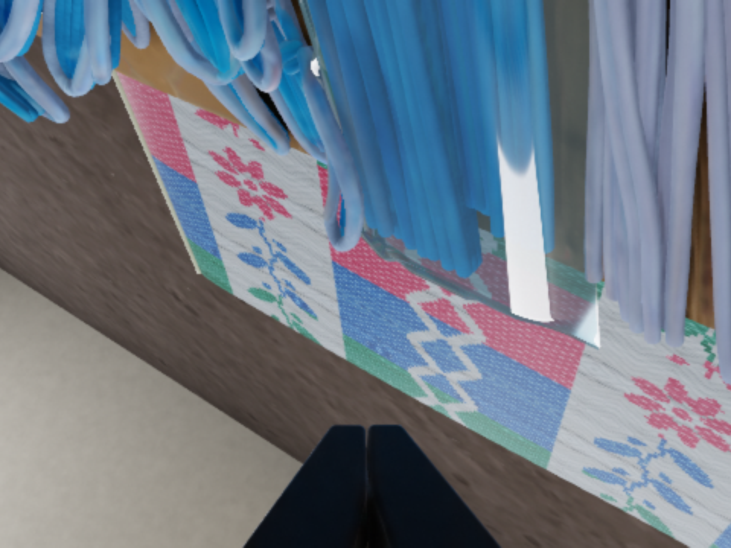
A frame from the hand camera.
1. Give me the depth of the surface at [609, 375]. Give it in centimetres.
Looks like 92.6 centimetres.
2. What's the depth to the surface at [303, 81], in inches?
Roughly 12.3 inches from the viewpoint.
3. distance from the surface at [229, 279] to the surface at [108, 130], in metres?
Approximately 0.639 metres.
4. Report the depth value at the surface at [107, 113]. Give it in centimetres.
Around 177.1 centimetres.
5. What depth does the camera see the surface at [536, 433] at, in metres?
Somewhere near 1.124 metres.
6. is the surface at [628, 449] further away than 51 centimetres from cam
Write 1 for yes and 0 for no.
1
